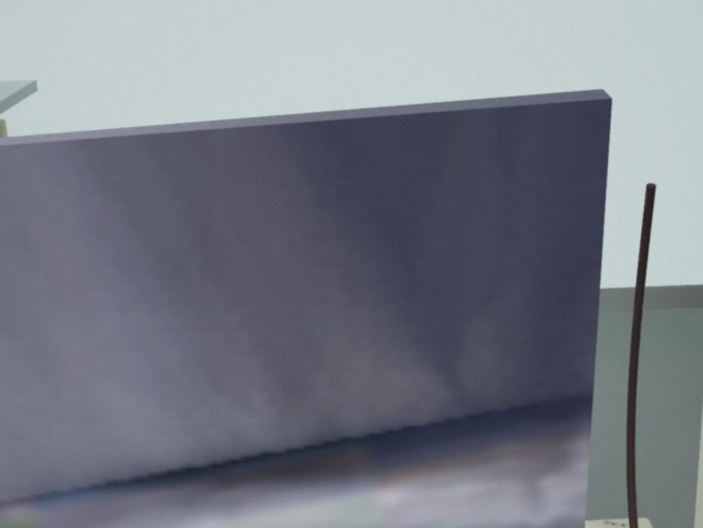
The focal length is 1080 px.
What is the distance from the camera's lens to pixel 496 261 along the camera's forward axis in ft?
1.880

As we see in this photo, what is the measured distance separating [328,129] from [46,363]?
0.703 feet

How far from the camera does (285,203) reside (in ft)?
1.846

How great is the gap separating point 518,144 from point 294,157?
0.375 ft

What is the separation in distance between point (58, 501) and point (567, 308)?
32.7cm

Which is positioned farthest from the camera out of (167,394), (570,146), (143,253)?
(167,394)

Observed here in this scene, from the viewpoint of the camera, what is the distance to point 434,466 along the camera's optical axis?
0.637 m

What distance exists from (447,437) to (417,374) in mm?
48

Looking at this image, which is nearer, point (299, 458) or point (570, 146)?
point (570, 146)

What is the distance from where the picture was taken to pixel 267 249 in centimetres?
57.5

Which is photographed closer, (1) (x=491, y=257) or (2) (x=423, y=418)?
(1) (x=491, y=257)

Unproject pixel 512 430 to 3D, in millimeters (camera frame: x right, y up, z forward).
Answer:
(94, -97, 623)

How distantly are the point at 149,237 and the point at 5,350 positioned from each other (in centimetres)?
11.3

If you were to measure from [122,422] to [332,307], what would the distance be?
147mm

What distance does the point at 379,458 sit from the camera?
635mm

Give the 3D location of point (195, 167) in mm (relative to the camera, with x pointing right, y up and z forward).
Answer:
(-80, 49, 556)

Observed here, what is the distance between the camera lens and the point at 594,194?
21.79 inches

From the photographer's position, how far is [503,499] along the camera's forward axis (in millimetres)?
647

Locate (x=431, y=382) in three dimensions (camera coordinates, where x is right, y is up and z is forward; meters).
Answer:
(0.045, -0.067, 0.610)

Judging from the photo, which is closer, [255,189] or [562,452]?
[255,189]

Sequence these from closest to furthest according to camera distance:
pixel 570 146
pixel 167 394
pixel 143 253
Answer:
1. pixel 570 146
2. pixel 143 253
3. pixel 167 394

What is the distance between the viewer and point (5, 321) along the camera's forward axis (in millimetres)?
602

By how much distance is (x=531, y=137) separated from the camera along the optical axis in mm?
540
